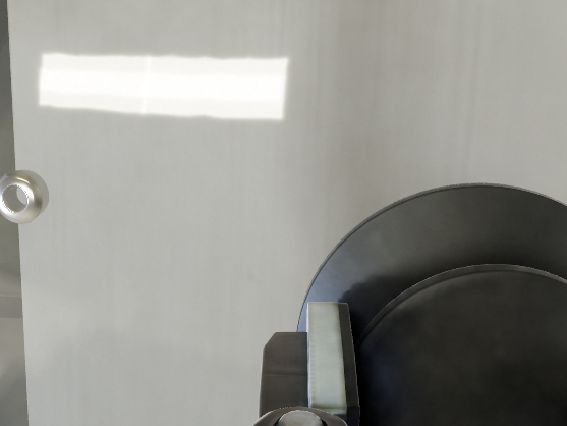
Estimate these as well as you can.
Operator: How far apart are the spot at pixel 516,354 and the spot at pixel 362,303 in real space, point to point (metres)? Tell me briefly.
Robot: 0.029 m
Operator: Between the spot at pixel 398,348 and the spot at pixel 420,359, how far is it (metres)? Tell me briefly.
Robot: Around 0.004 m, point to point.
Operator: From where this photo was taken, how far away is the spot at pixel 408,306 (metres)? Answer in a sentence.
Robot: I'd estimate 0.148 m.
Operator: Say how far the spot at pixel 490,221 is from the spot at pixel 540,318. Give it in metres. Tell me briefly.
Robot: 0.022 m
